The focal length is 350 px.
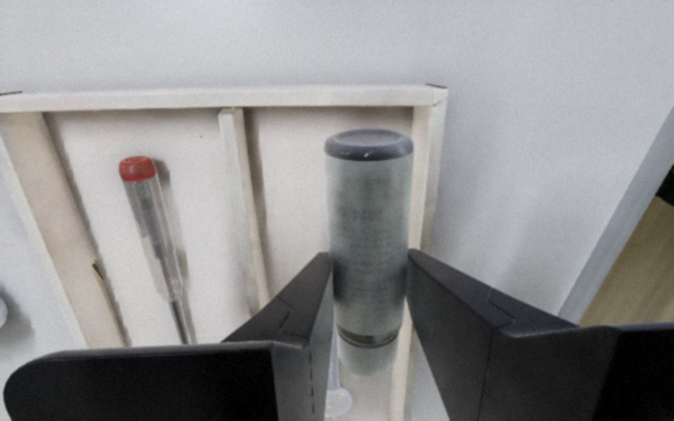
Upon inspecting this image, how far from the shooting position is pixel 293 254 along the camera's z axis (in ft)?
0.631

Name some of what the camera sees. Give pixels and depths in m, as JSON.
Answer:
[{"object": "small bottle", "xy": [367, 288], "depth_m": 0.097}]

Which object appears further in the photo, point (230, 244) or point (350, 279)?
point (230, 244)

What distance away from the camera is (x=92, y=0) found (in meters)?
0.138

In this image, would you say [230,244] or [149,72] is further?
[230,244]

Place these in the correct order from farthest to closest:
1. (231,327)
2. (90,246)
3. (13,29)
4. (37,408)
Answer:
(231,327) → (90,246) → (13,29) → (37,408)

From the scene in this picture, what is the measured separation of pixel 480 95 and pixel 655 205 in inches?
49.06

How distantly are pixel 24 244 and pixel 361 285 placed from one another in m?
0.190

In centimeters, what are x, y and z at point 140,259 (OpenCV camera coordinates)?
(-10.6, 2.6, 18.8)

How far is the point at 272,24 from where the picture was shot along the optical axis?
146 mm

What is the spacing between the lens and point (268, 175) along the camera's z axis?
0.172 metres

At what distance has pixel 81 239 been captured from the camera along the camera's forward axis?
17.5 cm

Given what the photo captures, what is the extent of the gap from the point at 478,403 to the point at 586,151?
0.164 metres

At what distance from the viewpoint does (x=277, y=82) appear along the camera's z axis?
0.510ft

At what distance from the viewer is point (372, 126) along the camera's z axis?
0.165 m

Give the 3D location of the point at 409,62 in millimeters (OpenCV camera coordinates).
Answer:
(32, -66, 155)

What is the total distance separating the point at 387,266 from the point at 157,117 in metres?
0.127

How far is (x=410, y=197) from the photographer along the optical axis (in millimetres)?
93
